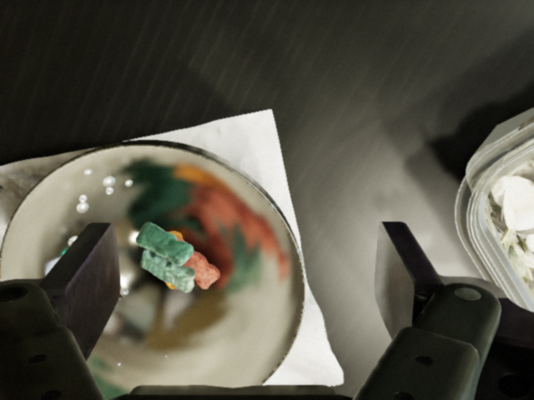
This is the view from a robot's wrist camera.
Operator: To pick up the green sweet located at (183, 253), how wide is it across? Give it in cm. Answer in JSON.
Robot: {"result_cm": 1.1}
